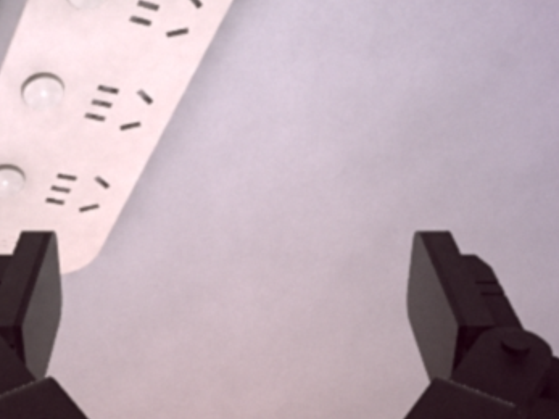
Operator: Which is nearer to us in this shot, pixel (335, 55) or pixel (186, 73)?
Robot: pixel (186, 73)
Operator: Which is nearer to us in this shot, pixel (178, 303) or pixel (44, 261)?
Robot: pixel (44, 261)
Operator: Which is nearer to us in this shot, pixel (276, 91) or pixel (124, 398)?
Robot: pixel (276, 91)
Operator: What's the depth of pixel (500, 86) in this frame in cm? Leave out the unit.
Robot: 42.6
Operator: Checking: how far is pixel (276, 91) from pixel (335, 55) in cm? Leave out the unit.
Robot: 2.9
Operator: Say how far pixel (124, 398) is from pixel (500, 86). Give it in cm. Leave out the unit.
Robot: 25.9
